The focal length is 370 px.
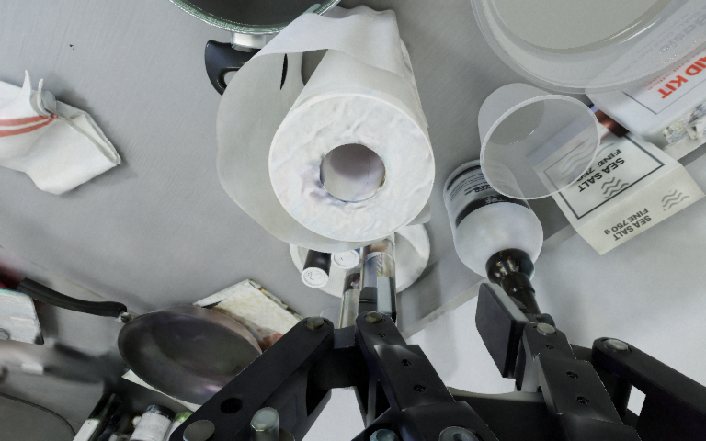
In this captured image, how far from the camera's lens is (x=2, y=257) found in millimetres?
708

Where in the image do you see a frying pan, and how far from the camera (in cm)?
(175,355), 84.2 cm

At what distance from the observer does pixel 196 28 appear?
449 millimetres

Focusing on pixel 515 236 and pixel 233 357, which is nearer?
pixel 515 236

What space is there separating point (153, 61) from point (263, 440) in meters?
0.527

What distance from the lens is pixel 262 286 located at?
700 mm

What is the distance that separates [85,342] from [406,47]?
3.035ft

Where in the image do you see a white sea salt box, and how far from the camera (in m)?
(609, 198), 0.362 m

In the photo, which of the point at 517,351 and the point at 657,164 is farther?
the point at 657,164

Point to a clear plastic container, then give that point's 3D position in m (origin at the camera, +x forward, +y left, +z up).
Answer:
(523,120), at (0.483, -0.221, 0.130)

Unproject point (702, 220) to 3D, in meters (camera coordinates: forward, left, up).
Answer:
(0.355, -0.334, 0.000)

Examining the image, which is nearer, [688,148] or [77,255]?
[688,148]

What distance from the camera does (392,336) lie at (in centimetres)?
10.9

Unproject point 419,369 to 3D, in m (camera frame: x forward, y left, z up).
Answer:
(0.087, -0.016, -0.035)

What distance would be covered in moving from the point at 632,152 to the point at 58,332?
1.097 meters

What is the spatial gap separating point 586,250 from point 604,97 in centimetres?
17.3

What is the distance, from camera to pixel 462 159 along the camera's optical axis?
20.52 inches

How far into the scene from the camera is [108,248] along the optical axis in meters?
0.673

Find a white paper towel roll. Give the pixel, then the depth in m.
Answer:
(309, 180), 0.237 m

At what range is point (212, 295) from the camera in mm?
716

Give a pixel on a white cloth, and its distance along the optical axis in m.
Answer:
[55, 157], 0.553 m

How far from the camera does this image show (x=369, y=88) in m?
0.213
